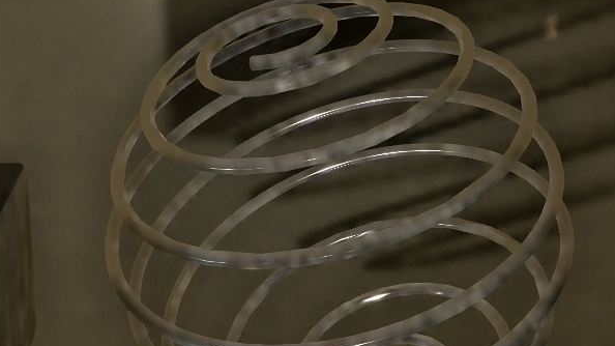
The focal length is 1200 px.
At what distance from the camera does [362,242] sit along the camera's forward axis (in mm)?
110

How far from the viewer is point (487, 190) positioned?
115 mm

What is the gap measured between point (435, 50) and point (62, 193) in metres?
0.055

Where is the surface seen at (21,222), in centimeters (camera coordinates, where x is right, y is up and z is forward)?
(-3.0, -0.5, 12.7)

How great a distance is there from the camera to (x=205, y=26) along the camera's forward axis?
156 mm

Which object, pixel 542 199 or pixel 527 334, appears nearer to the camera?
pixel 527 334

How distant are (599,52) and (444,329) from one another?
4.5cm

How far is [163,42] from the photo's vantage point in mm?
156

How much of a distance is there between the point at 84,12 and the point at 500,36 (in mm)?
54

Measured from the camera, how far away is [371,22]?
0.511 feet

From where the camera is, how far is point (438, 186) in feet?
0.540

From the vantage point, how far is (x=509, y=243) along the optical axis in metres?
0.150

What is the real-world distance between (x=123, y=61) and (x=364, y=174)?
3.6cm

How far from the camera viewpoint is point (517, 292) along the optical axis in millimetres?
171

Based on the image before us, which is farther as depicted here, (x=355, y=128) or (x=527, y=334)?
(x=355, y=128)

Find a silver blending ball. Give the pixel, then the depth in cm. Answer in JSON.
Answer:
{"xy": [344, 154], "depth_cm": 11.1}

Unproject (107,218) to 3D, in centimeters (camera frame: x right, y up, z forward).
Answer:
(-2.8, -0.6, 16.6)

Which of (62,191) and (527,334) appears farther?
(62,191)
